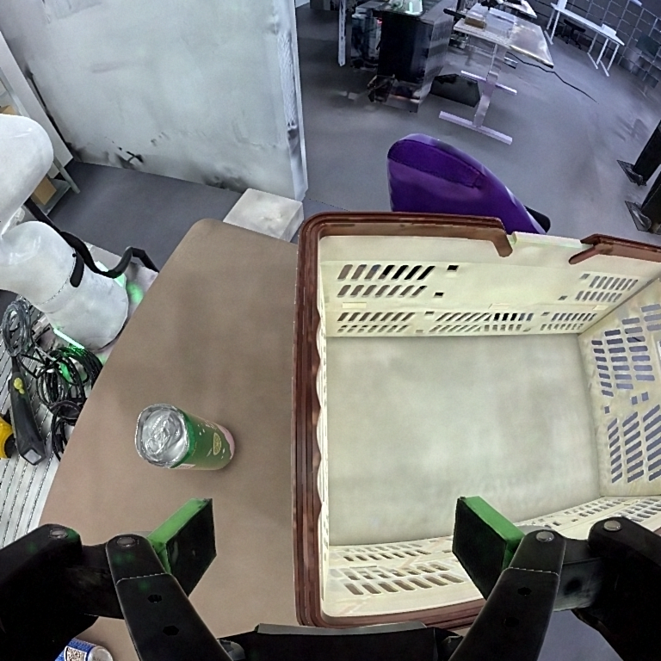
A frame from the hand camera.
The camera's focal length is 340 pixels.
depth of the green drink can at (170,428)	24.0 cm.
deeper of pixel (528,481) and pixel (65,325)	Pixel (65,325).
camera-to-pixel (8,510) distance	39.4 cm.
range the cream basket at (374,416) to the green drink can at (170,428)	21.5 cm.
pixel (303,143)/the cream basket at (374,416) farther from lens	Pixel (303,143).
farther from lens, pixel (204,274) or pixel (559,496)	Pixel (204,274).
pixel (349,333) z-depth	38.2 cm.
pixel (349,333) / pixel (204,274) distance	22.1 cm.
